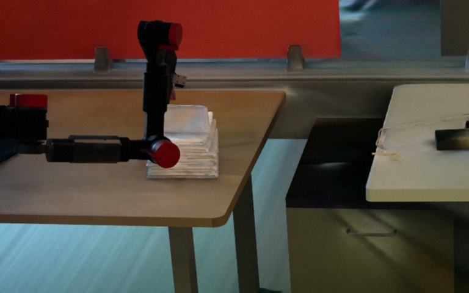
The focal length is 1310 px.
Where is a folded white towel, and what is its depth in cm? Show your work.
Location: (185, 119)
Edge pixels: (186, 133), (188, 105)
Apparent size = sqrt((188 - 186)**2 + (133 - 105)**2) = 28 px
Real size ~ 7.7 cm
Depth = focal length * real size / apparent size = 1310 * 7.7 / 28 = 360.2 cm
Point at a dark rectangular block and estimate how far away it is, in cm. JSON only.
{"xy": [454, 143], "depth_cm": 342.1}
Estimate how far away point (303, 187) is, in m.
3.529
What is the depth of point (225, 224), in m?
4.865
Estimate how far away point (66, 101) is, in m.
4.045
